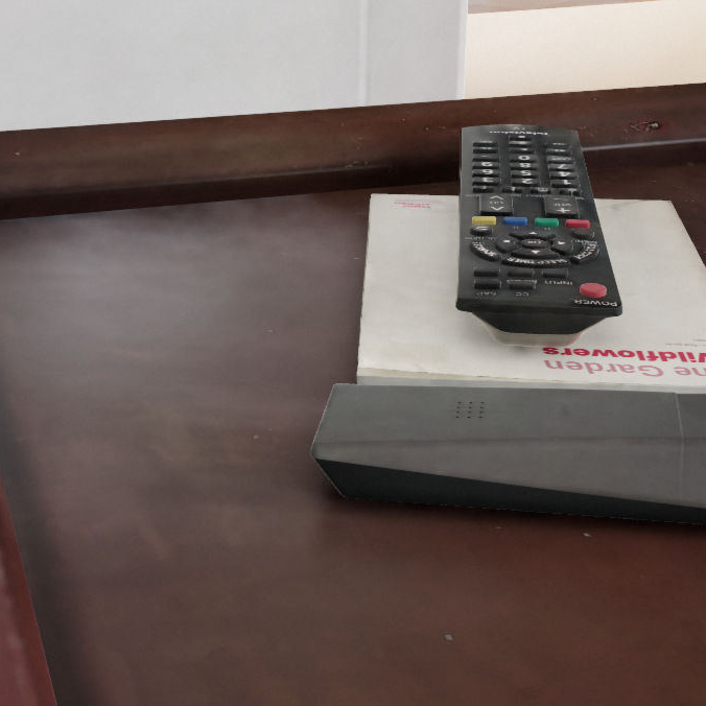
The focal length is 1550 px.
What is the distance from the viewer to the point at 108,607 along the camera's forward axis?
0.365 metres

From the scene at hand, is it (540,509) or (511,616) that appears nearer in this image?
(511,616)

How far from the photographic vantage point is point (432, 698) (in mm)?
333

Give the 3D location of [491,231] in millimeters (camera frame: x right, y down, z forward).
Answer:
(47, -41, 521)

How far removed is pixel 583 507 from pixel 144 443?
0.127 metres

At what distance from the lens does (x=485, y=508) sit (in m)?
0.407

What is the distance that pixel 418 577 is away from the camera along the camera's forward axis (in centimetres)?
37.9

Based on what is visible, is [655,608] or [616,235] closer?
[655,608]

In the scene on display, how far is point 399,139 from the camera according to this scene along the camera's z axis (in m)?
0.678

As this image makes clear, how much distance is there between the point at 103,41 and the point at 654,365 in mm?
1341

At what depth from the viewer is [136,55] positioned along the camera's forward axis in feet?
5.703

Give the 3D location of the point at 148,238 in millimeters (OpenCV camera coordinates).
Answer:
(-80, -45, 611)

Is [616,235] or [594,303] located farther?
[616,235]

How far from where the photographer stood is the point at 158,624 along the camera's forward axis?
1.177 feet

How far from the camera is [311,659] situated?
0.346m

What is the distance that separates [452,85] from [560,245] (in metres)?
1.393

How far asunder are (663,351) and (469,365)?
0.211ft
